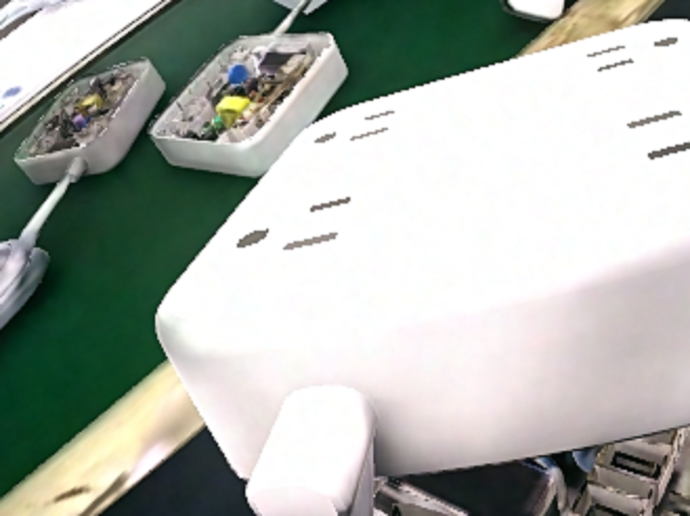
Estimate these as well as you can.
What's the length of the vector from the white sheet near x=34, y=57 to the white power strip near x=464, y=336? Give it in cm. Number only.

74.7

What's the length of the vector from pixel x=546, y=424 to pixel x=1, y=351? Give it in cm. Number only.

36.8

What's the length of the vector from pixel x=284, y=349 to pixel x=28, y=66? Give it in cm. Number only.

72.1

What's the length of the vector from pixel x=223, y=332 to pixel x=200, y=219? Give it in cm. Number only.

29.8

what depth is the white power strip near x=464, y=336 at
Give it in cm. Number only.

7.4

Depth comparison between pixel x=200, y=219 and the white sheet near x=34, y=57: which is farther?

white sheet near x=34, y=57

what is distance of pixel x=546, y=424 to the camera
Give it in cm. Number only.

7.8

